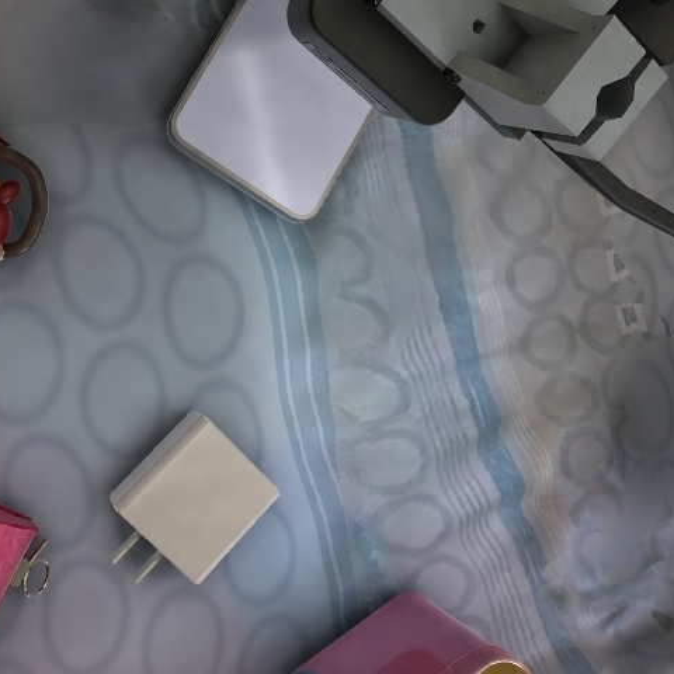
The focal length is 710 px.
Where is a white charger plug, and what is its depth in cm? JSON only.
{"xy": [228, 494], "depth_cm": 28.5}
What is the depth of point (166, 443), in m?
0.291
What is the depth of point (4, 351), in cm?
28.6
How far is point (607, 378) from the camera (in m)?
0.359
